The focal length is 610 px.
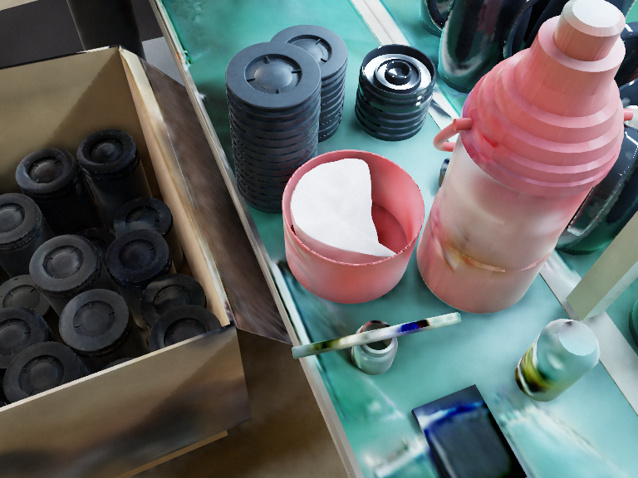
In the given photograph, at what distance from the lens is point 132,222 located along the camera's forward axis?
3.973ft

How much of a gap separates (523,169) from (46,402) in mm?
624

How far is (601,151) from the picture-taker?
1.812 ft

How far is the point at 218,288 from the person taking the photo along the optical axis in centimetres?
83.8

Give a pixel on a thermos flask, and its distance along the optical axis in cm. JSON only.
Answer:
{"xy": [521, 184], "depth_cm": 57.0}

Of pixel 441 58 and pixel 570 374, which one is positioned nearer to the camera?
pixel 570 374

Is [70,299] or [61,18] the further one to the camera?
[61,18]

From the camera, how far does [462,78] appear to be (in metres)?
0.982

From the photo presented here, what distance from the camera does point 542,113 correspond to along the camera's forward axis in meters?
0.536

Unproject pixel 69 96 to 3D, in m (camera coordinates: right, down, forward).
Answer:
(-0.457, -0.261, 1.123)

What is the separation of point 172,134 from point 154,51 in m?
0.770

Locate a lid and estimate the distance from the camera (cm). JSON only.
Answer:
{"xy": [255, 75], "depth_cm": 72.1}

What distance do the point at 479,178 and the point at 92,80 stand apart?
2.610 ft

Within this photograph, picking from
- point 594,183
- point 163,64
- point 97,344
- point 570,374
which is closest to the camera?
point 594,183

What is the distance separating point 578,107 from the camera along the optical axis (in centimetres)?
52.8

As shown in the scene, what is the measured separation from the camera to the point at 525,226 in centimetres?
62.6

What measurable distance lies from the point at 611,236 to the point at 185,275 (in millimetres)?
685

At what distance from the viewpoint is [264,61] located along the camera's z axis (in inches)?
29.04

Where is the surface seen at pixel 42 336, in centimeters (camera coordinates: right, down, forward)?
(-45.6, 16.1, 101.2)
